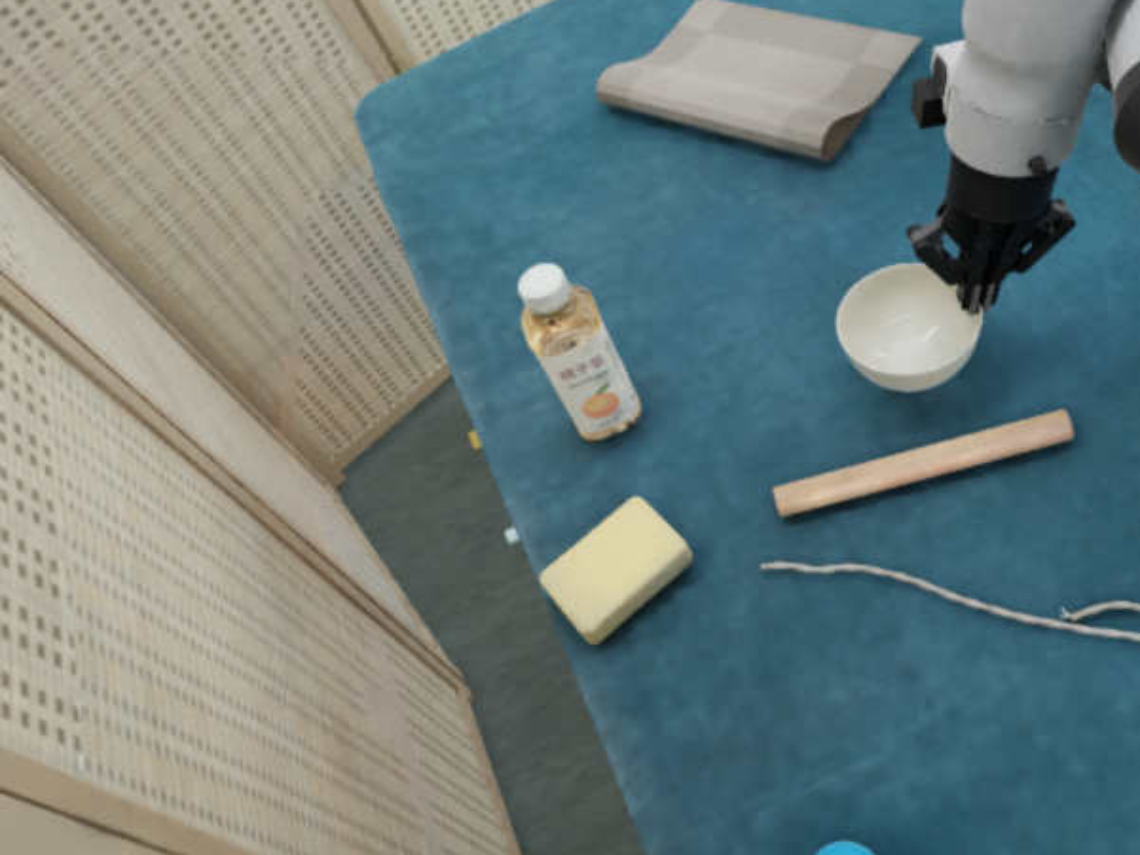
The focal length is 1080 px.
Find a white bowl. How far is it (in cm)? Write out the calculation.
Position in the image: (894, 330)
Endpoints: (849, 290), (963, 365)
Span in pixels = √((963 - 849)² + (365 - 290)²) = 136 px
Physical span ≈ 11.9 cm
Distance = focal length × physical span / span in pixels = 1080 × 11.9 / 136 = 94.5 cm
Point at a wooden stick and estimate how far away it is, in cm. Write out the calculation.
Position in the image: (850, 482)
Endpoints: (776, 502), (1071, 423)
Span in pixels = √((1071 - 776)² + (502 - 423)²) = 305 px
Physical span ≈ 24.1 cm
Distance = focal length × physical span / span in pixels = 1080 × 24.1 / 305 = 85.3 cm
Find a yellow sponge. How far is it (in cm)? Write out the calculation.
Position in the image: (617, 560)
Endpoints: (565, 612), (667, 524)
Span in pixels = √((667 - 565)² + (612 - 524)²) = 135 px
Physical span ≈ 10.7 cm
Distance = focal length × physical span / span in pixels = 1080 × 10.7 / 135 = 85.6 cm
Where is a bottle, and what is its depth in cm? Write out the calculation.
Position in the image: (577, 359)
Endpoints: (551, 380), (615, 348)
Span in pixels = √((615 - 551)² + (380 - 348)²) = 72 px
Physical span ≈ 6.1 cm
Distance = focal length × physical span / span in pixels = 1080 × 6.1 / 72 = 91.5 cm
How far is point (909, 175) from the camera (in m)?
1.079
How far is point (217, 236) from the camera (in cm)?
159.7
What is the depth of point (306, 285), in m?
1.746
